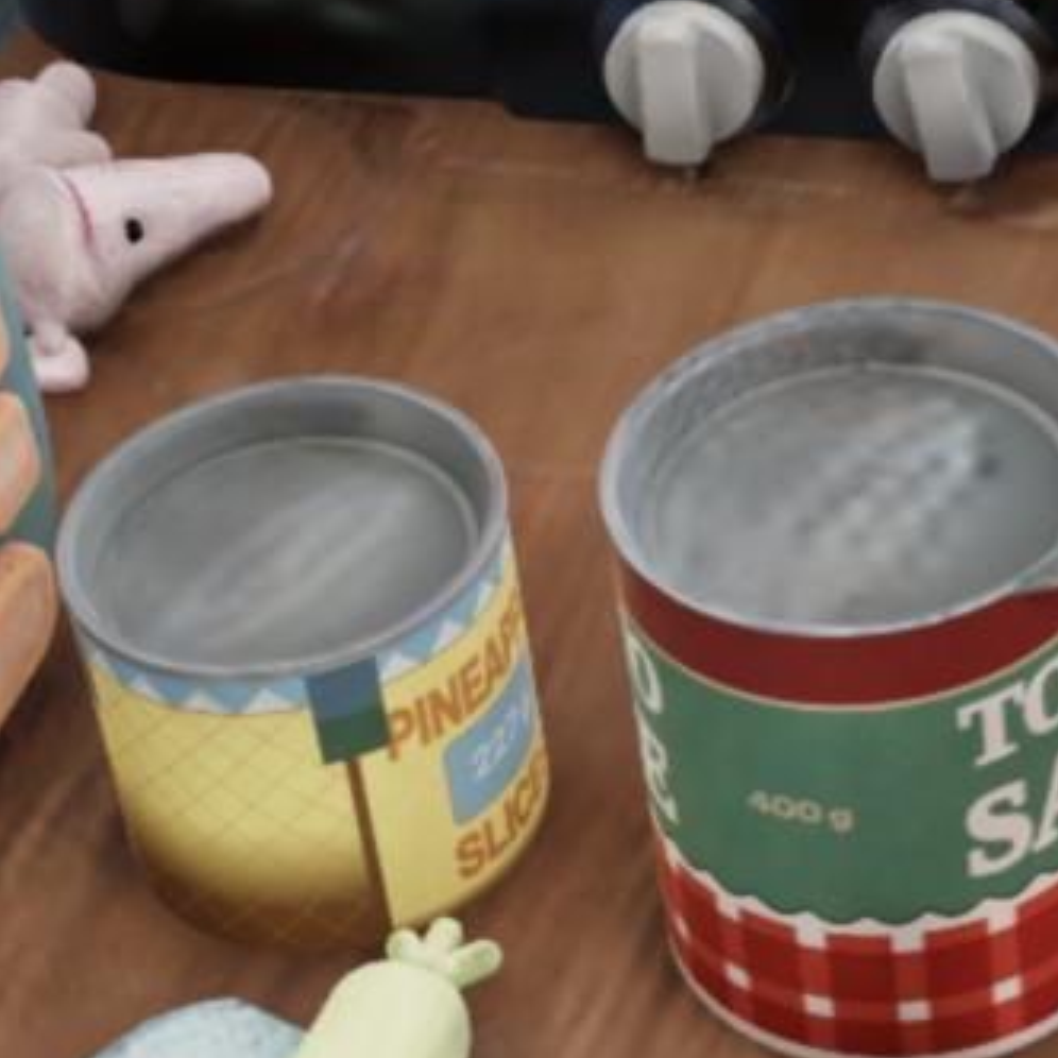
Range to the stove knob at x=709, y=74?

That's 69.4 cm.

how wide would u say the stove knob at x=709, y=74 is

I'd estimate 2.8 cm.

